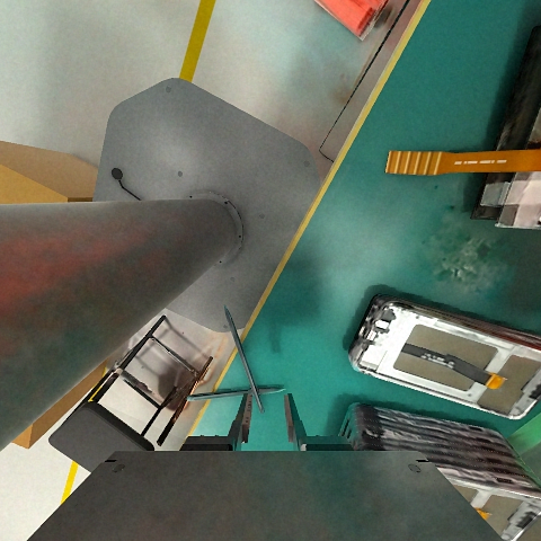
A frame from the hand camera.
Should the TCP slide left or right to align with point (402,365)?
Right!
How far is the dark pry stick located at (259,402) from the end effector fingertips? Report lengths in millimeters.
Around 70 mm to the dark pry stick located at (259,402).
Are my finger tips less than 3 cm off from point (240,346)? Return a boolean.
False
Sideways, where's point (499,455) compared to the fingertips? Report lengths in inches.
Approximately 8.8 in right.
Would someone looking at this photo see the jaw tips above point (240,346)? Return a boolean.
False.
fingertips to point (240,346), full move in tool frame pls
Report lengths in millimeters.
The hand-frame displacement from the fingertips to point (240,346) is 29 mm left, 35 mm up and 42 mm forward.
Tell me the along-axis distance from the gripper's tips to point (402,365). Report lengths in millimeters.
8 mm from the fingertips.
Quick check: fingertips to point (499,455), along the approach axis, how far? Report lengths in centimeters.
Still 2.8 cm.
